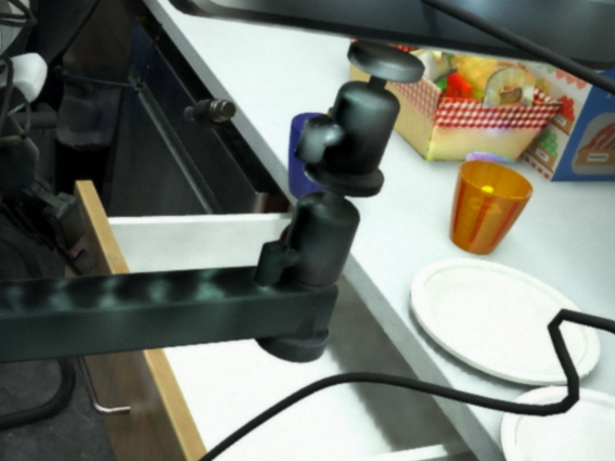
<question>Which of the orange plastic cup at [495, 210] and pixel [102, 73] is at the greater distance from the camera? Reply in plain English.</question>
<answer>Checking the orange plastic cup at [495, 210] against pixel [102, 73], the farther from the camera turns out to be pixel [102, 73].</answer>
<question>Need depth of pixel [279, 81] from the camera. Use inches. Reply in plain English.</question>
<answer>The camera depth at pixel [279, 81] is 48.5 inches.</answer>
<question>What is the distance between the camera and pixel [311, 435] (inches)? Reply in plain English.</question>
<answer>Pixel [311, 435] lies at roughly 34.7 inches from the camera.</answer>
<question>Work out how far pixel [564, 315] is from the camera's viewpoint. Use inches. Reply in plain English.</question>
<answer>Pixel [564, 315] sits 11.7 inches from the camera.</answer>
